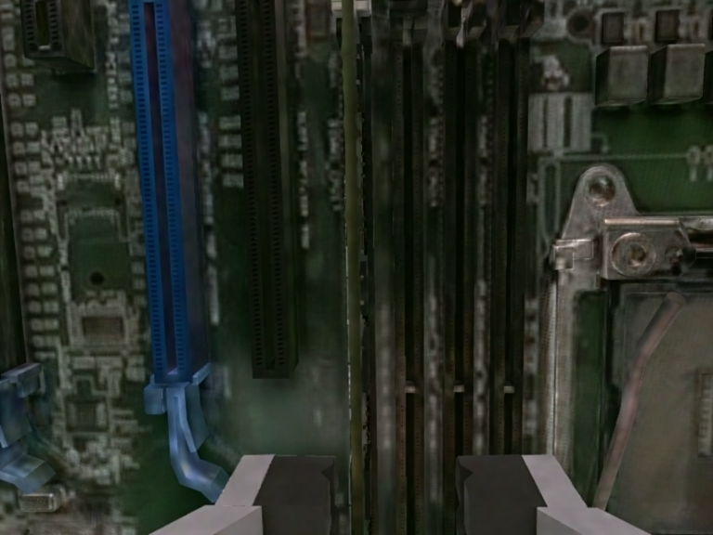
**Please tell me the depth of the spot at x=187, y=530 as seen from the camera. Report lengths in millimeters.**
roughly 66 millimeters

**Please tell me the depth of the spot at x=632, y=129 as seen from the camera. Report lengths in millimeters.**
roughly 110 millimeters

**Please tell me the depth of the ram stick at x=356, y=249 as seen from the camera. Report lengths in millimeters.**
roughly 83 millimeters

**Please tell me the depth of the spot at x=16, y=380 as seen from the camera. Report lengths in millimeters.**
roughly 116 millimeters

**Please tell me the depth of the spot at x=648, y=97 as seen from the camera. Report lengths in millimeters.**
roughly 109 millimeters

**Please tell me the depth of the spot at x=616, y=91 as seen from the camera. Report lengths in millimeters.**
roughly 103 millimeters

